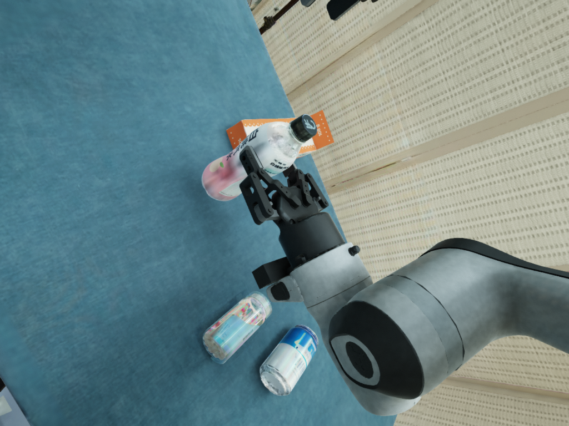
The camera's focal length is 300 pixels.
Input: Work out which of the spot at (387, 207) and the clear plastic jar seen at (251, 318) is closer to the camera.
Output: The clear plastic jar seen at (251, 318).
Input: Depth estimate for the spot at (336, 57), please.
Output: Roughly 1242 millimetres.
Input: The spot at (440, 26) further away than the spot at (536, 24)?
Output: Yep.
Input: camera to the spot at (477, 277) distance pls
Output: Roughly 260 millimetres.
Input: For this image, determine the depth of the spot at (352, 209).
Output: Roughly 1292 millimetres.
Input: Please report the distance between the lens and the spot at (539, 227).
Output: Roughly 885 millimetres.
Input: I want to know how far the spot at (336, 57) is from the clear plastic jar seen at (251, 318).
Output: Roughly 1158 millimetres.
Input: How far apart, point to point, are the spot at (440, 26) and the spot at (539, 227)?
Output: Roughly 724 millimetres.
